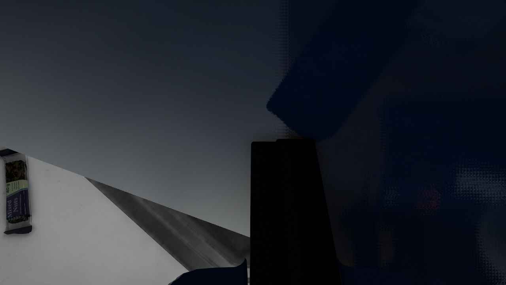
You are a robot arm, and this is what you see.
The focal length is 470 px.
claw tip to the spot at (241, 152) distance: 2cm
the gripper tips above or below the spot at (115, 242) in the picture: above
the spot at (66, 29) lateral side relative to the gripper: left
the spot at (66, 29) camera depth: 8cm
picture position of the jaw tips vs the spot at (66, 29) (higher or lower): lower
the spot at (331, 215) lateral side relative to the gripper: right
